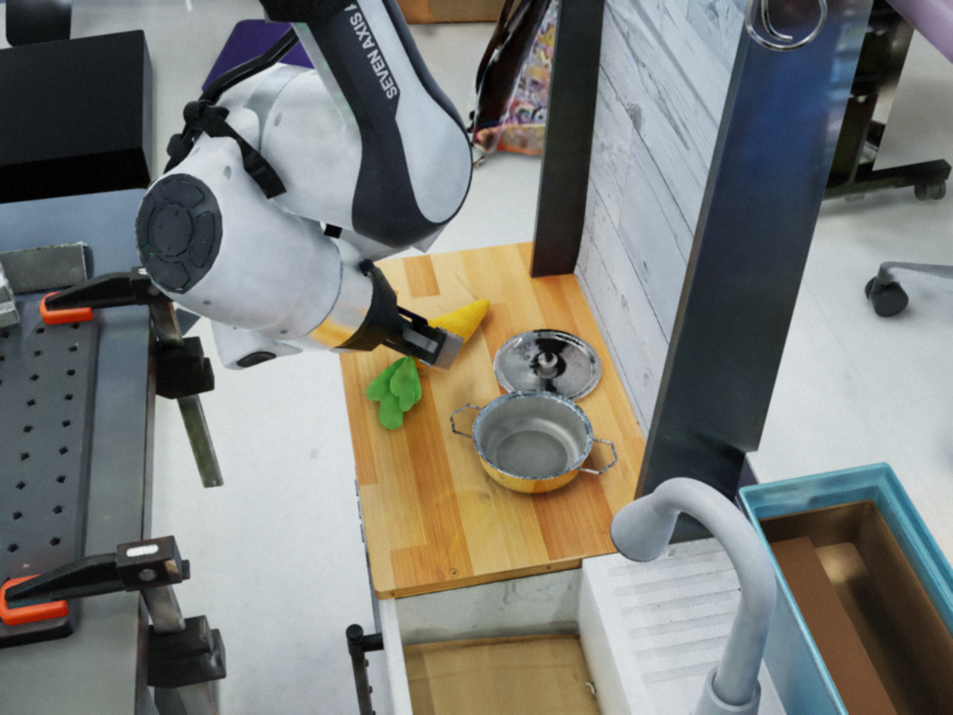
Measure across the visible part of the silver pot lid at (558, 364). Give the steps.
Actual size ≈ 9.8 cm
Endpoints: (495, 355), (601, 371)
Apparent size = √((601 − 495)² + (371 − 355)²) = 107 px
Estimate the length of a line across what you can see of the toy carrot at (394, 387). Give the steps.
Actual size ≈ 4.0 cm
Endpoints: (378, 375), (415, 402)
Apparent size = √((415 − 378)² + (402 − 375)²) = 46 px
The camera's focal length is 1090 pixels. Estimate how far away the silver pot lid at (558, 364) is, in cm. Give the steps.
Distance = focal length × actual size ÷ apparent size = 1090 × 9.8 ÷ 107 = 99.8 cm
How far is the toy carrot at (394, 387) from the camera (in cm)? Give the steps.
Distance = focal length × actual size ÷ apparent size = 1090 × 4.0 ÷ 46 = 94.8 cm
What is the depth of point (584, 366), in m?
0.996
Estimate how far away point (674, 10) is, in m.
0.738
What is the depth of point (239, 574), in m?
1.524
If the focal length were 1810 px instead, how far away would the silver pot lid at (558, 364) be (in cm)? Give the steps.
Distance = focal length × actual size ÷ apparent size = 1810 × 9.8 ÷ 107 = 165.8 cm
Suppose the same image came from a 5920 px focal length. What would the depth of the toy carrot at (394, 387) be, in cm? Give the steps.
Distance = focal length × actual size ÷ apparent size = 5920 × 4.0 ÷ 46 = 514.8 cm
